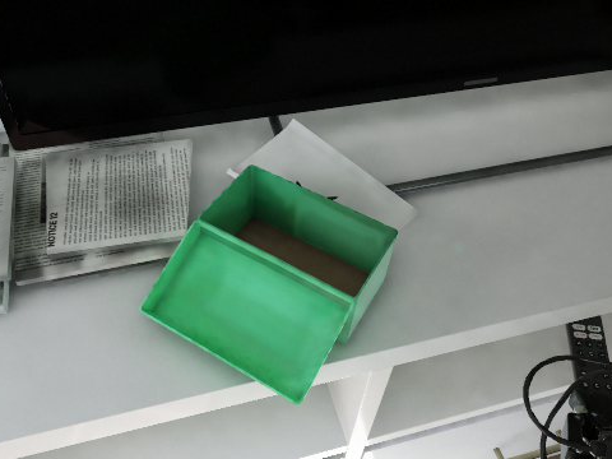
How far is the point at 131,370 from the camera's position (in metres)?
0.40

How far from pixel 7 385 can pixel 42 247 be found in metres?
0.12

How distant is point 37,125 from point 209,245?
0.20 m

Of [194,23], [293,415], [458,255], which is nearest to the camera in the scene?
[194,23]

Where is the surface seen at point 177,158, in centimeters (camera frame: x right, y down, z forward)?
(-12.4, -6.8, 52.5)

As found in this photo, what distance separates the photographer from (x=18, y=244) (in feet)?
1.49

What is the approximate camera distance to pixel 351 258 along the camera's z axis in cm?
47.5

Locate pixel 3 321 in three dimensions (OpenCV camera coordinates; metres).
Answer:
(-0.238, 0.073, 0.424)

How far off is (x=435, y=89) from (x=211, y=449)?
44.5 cm

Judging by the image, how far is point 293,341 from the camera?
0.39m

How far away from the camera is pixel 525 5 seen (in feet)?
1.79

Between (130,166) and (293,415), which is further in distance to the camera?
(293,415)

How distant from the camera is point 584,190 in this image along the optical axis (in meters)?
0.56

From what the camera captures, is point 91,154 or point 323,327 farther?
point 91,154

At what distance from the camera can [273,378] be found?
0.38 m

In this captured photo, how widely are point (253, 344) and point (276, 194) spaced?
5.47 inches

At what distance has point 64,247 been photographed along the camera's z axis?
0.45 metres
